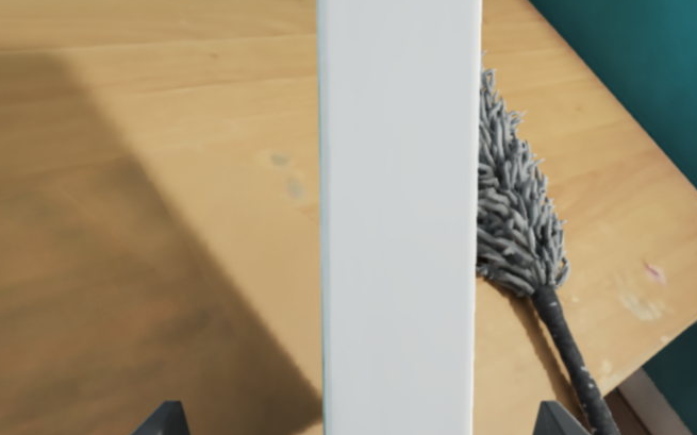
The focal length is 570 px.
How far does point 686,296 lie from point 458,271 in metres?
0.725

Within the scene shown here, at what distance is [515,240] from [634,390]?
120.6cm

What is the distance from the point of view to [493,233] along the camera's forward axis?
57.4 centimetres

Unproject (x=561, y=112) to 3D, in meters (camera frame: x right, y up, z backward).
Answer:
(0.309, 0.153, -0.819)

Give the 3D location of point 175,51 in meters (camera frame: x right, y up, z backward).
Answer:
(-0.175, 0.167, -0.583)

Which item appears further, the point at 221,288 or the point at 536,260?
the point at 536,260

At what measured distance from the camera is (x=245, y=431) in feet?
1.304

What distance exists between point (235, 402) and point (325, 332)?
34.6 centimetres

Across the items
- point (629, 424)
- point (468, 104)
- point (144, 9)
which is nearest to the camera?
point (468, 104)

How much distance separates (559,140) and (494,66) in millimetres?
144

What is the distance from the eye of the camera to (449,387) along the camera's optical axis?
8.8 centimetres

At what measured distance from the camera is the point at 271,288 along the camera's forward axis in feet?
1.542

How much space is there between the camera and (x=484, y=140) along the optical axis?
1.944 ft

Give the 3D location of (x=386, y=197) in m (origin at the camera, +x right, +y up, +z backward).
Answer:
(0.006, 0.003, -0.085)

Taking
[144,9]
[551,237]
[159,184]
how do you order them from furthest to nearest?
[144,9] > [551,237] > [159,184]

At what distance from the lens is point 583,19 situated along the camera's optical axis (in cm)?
92.6

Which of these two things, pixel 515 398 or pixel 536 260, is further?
pixel 536 260

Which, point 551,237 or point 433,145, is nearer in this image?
point 433,145

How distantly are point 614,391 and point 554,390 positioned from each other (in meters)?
1.211

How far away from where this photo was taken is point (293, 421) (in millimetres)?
414

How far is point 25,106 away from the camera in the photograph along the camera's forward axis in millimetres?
479

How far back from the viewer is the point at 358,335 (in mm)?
88

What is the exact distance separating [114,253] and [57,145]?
0.110 meters
